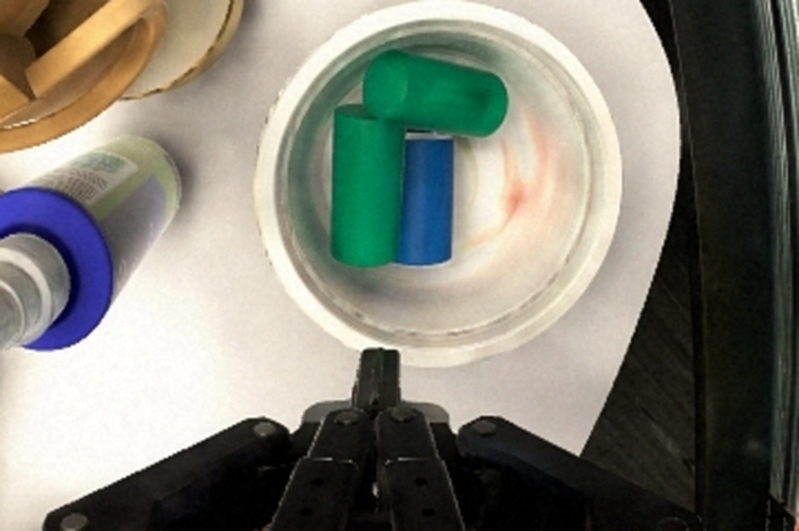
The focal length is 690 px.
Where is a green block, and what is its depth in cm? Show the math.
Pixel: (361, 173)
Endpoints: (332, 185), (402, 186)
Size in the image = √((402 − 332)² + (186 − 185)²) = 70 px
Actual size ≈ 3.0 cm
Depth = focal length × actual size ÷ size in the image = 690 × 3.0 ÷ 70 = 29.6 cm
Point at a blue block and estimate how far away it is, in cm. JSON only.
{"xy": [426, 164], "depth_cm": 30.0}
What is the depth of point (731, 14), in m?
0.328
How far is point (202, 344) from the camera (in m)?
0.346
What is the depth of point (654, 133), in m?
0.349
